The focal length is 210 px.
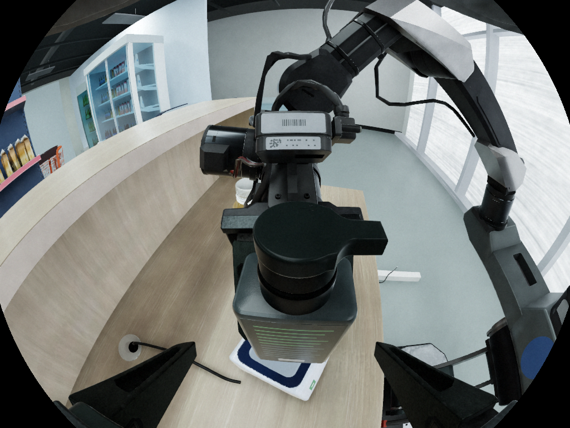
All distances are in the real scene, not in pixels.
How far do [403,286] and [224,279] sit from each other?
1.189m

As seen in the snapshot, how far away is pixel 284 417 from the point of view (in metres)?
0.176

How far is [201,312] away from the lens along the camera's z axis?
1.001ft

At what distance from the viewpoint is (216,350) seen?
25.3 centimetres

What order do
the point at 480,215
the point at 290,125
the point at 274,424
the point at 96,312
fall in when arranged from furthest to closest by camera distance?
the point at 480,215 > the point at 96,312 > the point at 274,424 > the point at 290,125

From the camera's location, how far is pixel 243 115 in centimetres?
55.0

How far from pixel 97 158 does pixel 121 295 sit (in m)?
0.289

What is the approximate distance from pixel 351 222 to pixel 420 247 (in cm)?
167.2

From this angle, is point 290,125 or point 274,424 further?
point 274,424

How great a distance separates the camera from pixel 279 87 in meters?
0.155

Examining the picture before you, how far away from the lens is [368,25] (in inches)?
4.81

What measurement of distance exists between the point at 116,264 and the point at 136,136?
0.814ft

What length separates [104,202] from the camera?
26.4 centimetres

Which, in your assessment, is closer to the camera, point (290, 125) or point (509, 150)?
point (290, 125)

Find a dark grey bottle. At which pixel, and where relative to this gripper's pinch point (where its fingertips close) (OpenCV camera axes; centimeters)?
(314,339), offset (1.6, -0.5, 1.0)

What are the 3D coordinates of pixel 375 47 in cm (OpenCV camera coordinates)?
(8.4, -15.5, 13.4)

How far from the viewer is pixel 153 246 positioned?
0.406 meters

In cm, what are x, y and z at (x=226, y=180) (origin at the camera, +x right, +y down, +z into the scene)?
(-19.8, -11.3, 67.7)
